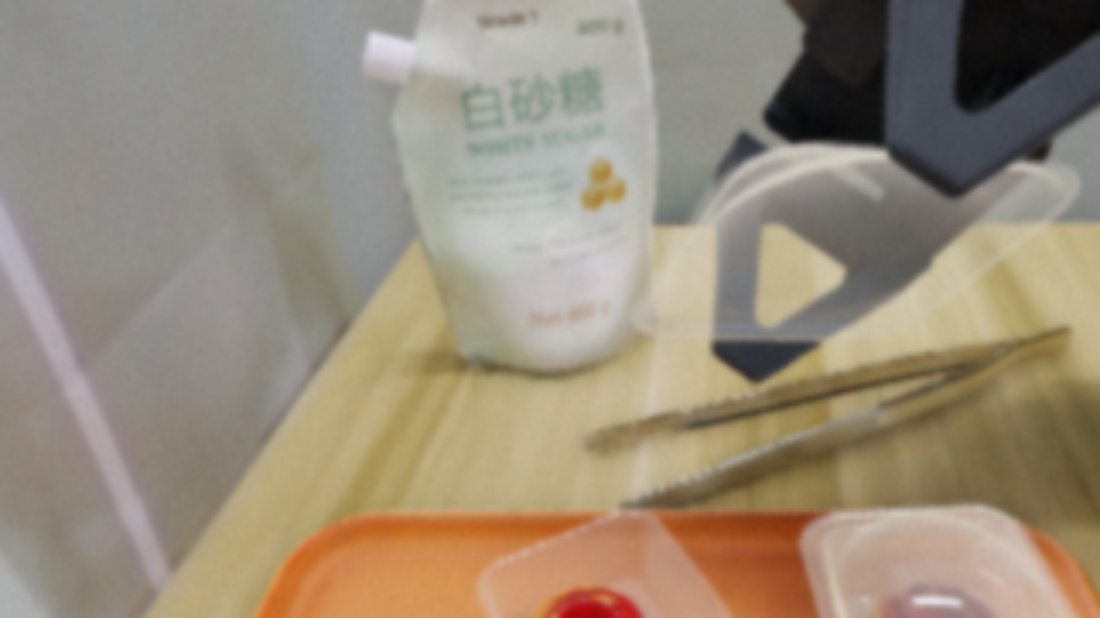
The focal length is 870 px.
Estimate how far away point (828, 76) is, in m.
0.258
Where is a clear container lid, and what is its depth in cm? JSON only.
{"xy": [794, 209], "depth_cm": 19.6}
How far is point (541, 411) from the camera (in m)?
0.427
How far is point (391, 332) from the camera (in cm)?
50.0
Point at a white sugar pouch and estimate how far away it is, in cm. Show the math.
Location: (514, 128)
Edges: (403, 184), (655, 161)
Span in pixels = sqrt((655 - 403)^2 + (184 - 161)^2) = 253 px
Real span ≈ 12.7 cm
Depth = focal length * real span / span in pixels = 870 * 12.7 / 253 = 43.7 cm
